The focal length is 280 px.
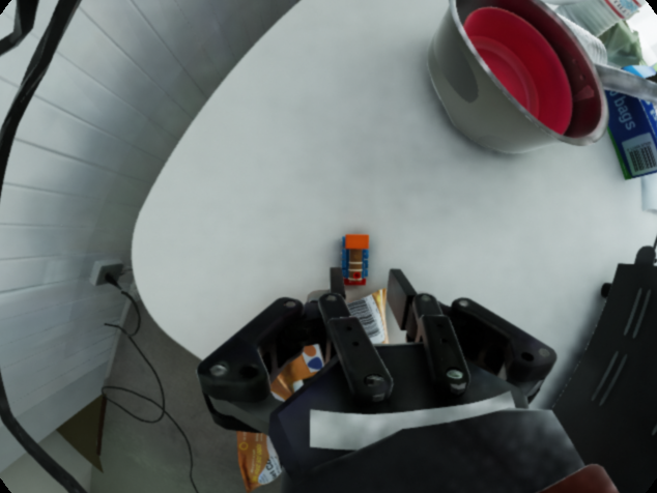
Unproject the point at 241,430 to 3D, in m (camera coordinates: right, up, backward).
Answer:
(-0.030, -0.064, -0.078)

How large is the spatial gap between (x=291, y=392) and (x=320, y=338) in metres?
0.050

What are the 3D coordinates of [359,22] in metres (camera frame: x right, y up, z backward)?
(0.028, 0.202, -0.191)

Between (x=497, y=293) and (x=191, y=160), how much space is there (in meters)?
0.271

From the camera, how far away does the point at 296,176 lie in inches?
7.60

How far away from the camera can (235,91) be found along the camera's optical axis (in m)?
0.190

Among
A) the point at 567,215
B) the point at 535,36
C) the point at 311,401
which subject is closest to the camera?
the point at 311,401

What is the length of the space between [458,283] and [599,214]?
0.215 metres

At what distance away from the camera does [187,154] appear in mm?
189

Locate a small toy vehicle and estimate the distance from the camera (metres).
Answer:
(355, 272), 0.180 metres

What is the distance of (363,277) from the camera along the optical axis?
0.628 feet

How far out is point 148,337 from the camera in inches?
36.34

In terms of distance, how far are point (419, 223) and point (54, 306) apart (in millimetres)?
903

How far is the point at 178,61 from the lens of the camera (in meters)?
0.537

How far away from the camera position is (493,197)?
0.199m

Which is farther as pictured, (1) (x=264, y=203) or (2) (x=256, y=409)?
(1) (x=264, y=203)

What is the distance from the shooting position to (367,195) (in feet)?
0.640

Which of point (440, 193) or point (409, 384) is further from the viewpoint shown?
point (440, 193)
